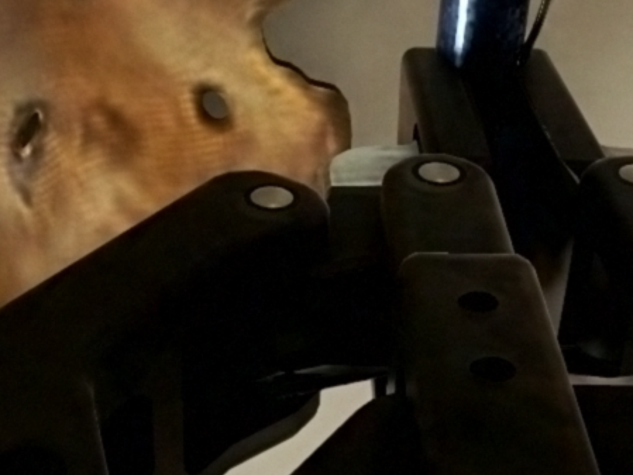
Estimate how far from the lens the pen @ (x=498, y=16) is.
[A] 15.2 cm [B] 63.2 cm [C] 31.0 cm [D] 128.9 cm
[A]
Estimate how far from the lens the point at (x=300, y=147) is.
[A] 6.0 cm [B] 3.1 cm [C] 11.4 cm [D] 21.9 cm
[D]
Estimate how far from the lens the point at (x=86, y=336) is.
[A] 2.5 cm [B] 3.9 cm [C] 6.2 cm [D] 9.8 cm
[D]
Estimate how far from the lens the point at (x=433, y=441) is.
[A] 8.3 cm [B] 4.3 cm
[A]
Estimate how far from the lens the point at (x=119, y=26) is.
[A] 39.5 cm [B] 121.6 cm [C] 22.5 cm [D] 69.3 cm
[C]
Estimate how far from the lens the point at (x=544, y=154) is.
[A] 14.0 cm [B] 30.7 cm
[A]
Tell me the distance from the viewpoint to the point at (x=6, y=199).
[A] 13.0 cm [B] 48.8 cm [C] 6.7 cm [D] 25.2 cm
[D]
